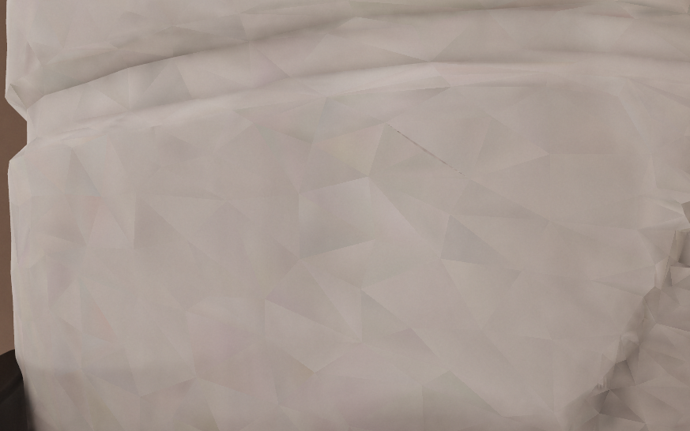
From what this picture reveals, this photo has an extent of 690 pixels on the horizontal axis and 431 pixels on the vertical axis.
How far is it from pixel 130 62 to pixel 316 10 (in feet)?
0.058

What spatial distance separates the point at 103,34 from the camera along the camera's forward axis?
82 millimetres

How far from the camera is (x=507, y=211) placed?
7.6 cm

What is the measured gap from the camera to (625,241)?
78 mm

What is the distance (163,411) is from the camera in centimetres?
7.9

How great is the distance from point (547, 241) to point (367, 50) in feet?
0.066

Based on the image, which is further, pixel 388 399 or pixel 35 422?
pixel 35 422

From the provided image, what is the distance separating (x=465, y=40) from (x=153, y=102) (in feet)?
0.086

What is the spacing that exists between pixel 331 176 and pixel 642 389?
1.19 inches

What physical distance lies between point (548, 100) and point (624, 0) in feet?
0.038

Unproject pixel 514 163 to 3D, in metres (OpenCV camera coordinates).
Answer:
(0.013, -0.004, 0.075)

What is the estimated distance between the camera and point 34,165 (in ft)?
0.294

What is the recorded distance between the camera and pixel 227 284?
7.7cm

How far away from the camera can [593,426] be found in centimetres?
7.7

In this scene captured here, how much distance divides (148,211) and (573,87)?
0.035 m

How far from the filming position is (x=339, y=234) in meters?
0.075

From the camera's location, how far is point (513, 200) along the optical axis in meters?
0.076

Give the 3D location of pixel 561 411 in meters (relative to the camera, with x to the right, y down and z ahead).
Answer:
(0.016, 0.015, 0.075)

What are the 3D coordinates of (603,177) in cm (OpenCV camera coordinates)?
(2.0, -0.3, 7.7)
